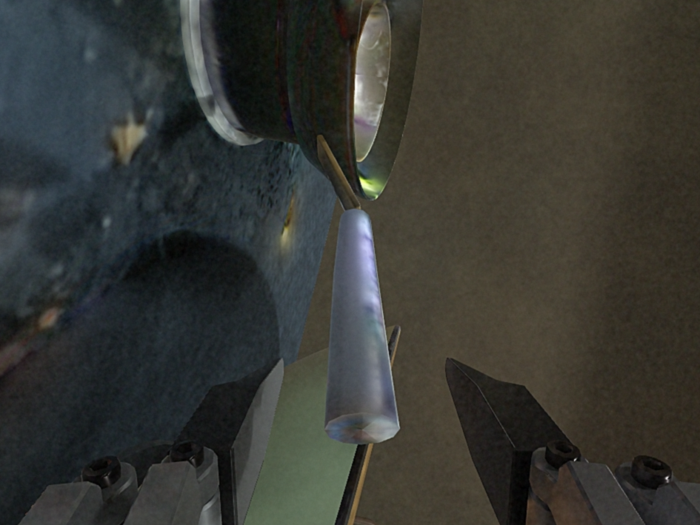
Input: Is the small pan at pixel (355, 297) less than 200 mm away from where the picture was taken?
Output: yes
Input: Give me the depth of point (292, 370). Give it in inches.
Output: 10.5 in
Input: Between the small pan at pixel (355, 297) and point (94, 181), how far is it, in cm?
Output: 16.6 cm
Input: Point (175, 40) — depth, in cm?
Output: 27.2 cm
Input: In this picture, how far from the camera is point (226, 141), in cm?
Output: 35.4 cm
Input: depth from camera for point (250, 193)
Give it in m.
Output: 0.414 m
